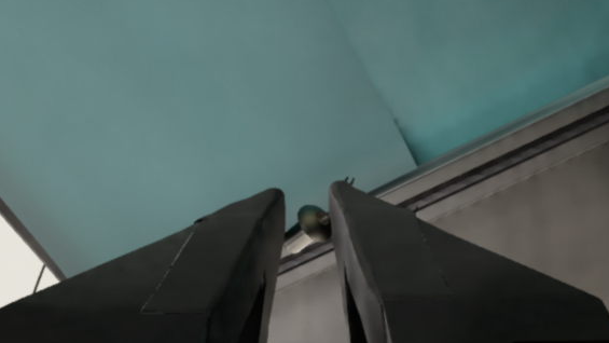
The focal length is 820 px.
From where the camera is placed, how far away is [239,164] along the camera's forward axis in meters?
0.295

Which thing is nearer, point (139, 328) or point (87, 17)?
point (139, 328)

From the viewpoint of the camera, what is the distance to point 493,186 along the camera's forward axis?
11.31 inches

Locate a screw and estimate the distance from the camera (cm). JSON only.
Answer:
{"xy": [308, 224], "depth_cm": 16.1}

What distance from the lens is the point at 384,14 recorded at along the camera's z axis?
269mm

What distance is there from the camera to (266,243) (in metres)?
0.142

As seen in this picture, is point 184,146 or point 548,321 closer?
point 548,321

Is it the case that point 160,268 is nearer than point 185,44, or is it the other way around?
point 160,268

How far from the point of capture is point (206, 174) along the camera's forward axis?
297 mm

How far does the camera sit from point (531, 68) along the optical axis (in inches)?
11.03

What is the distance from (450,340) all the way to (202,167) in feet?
0.710

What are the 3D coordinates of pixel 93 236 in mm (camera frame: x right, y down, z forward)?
(-80, 25, 308)

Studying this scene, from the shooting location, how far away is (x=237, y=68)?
0.908 feet

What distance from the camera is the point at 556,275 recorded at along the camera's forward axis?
0.334 meters

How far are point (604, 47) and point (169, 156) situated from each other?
155 mm

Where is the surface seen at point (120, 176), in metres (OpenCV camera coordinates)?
(-0.067, 0.002, 0.296)

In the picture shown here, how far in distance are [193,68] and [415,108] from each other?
0.257 ft
